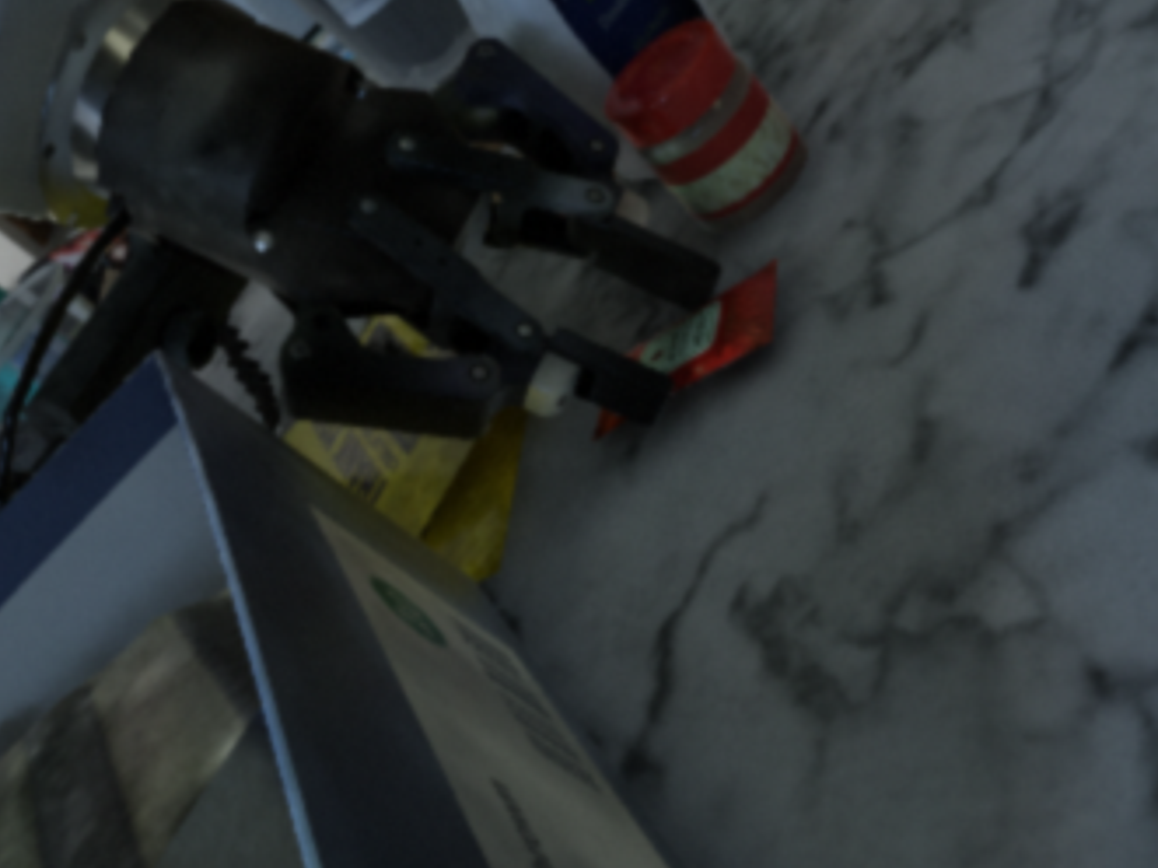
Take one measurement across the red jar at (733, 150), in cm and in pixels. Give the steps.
True size ≈ 4.3 cm
Opposite edges: (678, 200), (779, 109)
Size in pixels = √((779 - 678)² + (200 - 109)²) = 136 px
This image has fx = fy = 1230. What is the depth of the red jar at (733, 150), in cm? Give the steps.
Distance = focal length · true size / size in pixels = 1230 · 4.3 / 136 = 38.9 cm
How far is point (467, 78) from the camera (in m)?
0.38
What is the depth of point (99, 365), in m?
0.39
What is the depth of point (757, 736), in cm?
26.4
